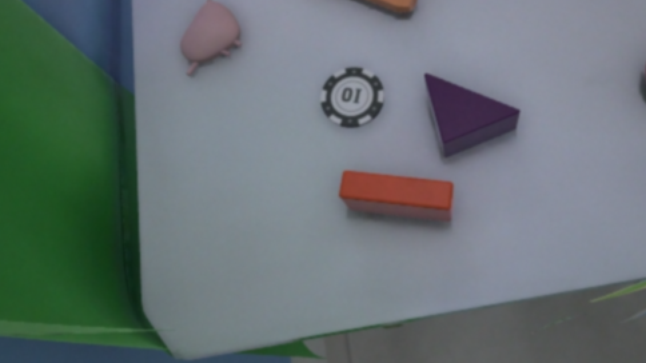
So how long's the orange rectangular block at pixel (431, 199) in inches?
Answer:
Maybe 2.4 inches.
Report the point-to-point distance between the purple triangle block at pixel (465, 124) and the orange rectangular block at pixel (431, 199). [inches]
Answer:
Best guess: 1.8 inches.
From the camera, how far is the purple triangle block at pixel (465, 124) in inches?
Answer:
Around 12.8 inches.
Tell me the distance between the camera and the orange rectangular block at pixel (431, 199). [inches]
Answer:
Maybe 12.2 inches.
